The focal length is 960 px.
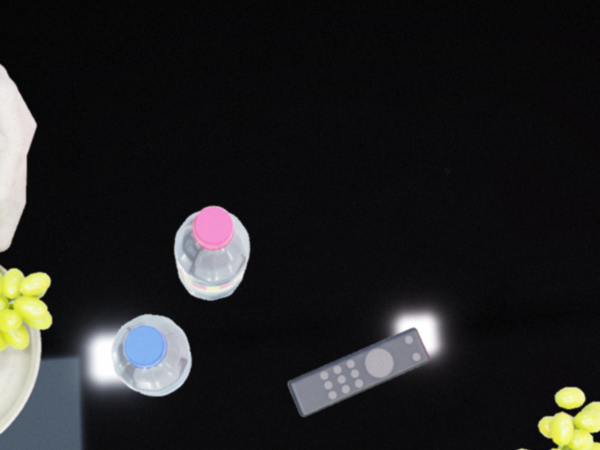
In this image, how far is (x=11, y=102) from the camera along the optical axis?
2.570 feet

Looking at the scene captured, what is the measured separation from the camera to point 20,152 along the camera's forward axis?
0.793m

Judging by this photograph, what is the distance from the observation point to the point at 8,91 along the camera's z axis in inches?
30.79

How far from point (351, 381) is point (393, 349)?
0.052 meters

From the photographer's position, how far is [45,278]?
2.839 feet

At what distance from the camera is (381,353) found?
93.6 cm

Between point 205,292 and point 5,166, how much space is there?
202 mm

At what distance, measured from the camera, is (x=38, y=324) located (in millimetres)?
872

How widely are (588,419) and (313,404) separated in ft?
0.840

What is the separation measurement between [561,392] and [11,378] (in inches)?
20.43

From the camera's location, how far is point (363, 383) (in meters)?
0.930

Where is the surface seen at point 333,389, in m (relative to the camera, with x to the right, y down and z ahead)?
(0.032, 0.158, 0.926)

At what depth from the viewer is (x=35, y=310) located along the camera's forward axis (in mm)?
852

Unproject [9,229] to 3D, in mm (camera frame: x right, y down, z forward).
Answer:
(-275, 4, 912)

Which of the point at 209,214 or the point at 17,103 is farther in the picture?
the point at 17,103

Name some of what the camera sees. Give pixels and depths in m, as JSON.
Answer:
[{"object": "bottle", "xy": [204, 275], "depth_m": 0.783}, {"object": "remote control", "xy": [410, 349], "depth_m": 0.941}]
